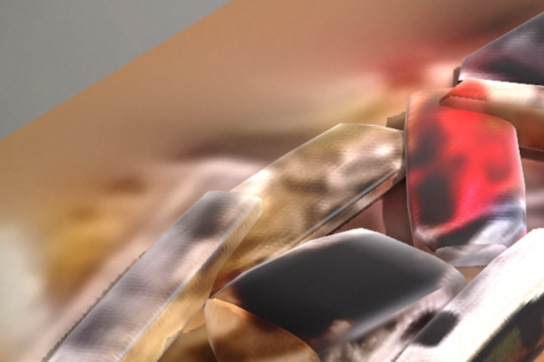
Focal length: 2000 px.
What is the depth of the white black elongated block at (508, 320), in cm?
72.0
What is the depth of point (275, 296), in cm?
69.7
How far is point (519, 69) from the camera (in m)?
0.921
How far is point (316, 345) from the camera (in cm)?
67.1
